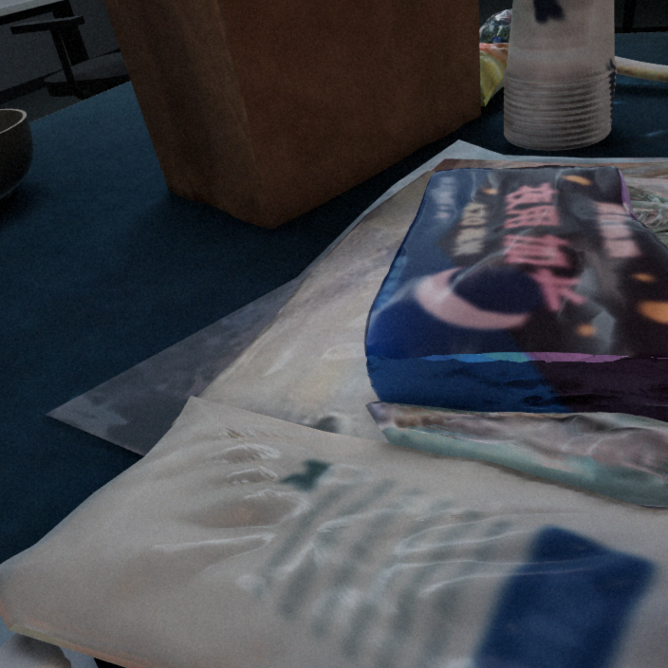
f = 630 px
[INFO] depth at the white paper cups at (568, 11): 378 mm
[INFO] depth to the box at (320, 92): 378 mm
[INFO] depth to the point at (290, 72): 357 mm
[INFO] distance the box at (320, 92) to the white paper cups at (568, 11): 163 mm
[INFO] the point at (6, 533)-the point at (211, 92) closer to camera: the point at (6, 533)
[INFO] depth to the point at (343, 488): 182 mm
